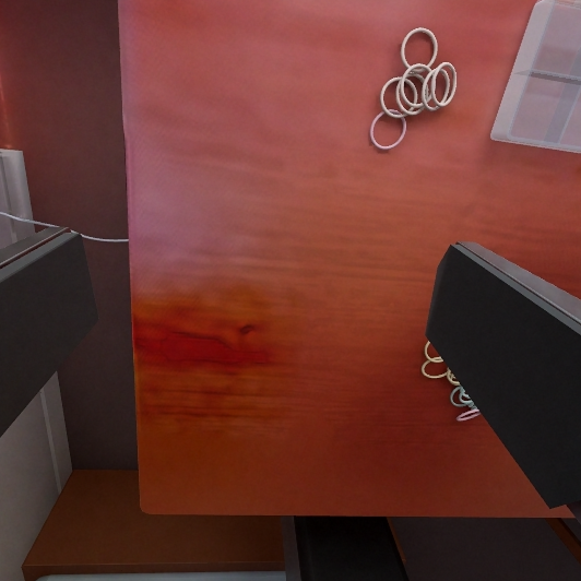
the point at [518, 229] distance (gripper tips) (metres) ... 0.210
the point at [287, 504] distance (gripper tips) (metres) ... 0.294
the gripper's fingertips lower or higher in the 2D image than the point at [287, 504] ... higher
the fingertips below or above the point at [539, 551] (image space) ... above
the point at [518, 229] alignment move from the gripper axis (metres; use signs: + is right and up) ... (0.160, -0.030)
